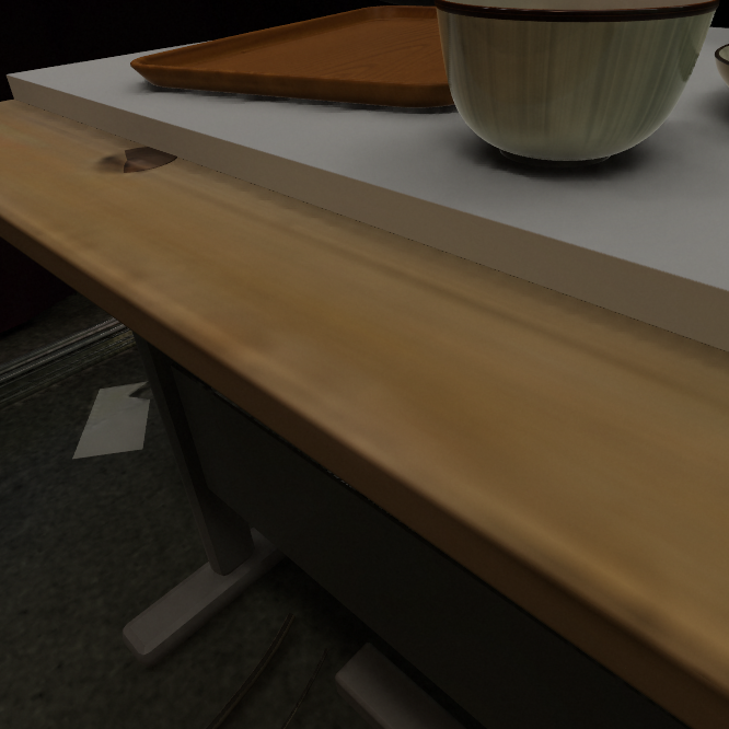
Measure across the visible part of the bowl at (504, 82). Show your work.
Real size ≈ 9.5 cm
Opposite edges: (446, 74), (690, 74)
Size in the image = 690 − 446 = 244 px
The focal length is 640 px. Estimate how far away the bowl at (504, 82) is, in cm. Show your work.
Depth = focal length × real size / size in the image = 640 × 9.5 / 244 = 24.9 cm
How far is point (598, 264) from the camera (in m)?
0.21
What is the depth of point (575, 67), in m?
0.23
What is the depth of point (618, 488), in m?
0.15
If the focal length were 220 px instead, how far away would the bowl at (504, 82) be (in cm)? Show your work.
Depth = focal length × real size / size in the image = 220 × 9.5 / 244 = 8.6 cm
